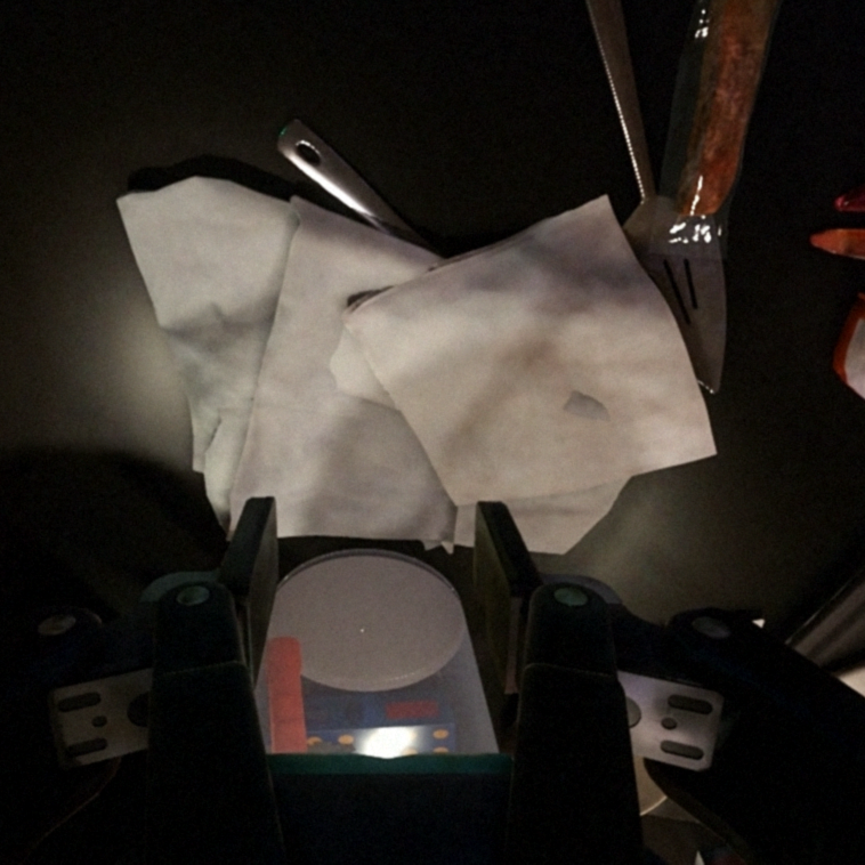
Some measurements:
From this vantage point, how far off is the white towels located at x=280, y=264 in cm? Digits only.
Answer: 36.2
When you look at this photo, can you tell me which of the two, the slotted metal utensil located at x=709, y=317 or the wrapped snack, is positioned farther away from the camera that took it?
Answer: slotted metal utensil
I'm curious how wide the white napkin is. Give it in cm. Digits only.
Answer: 16.2
Q: distance between the wrapped snack located at x=708, y=128 and the white towels located at x=280, y=264 in cm? Digits only.
Answer: 23.0
